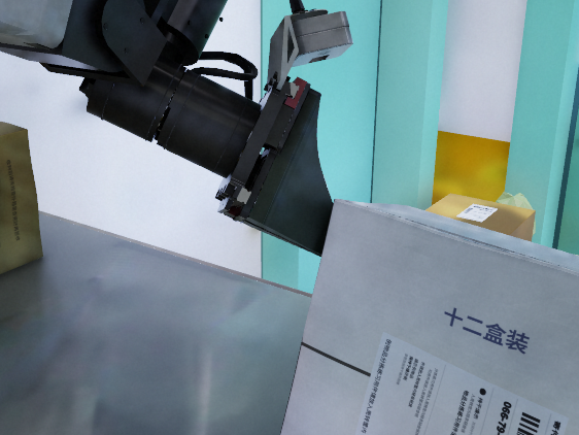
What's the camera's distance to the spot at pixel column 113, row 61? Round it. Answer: 0.46 m.
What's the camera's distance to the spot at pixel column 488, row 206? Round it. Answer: 2.25 m.
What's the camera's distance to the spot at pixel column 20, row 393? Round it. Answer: 0.69 m.
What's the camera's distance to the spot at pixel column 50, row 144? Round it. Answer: 1.33 m.
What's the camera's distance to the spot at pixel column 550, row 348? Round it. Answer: 0.42 m.
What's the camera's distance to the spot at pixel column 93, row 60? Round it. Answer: 0.44 m.
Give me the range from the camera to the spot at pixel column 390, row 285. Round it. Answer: 0.49 m.
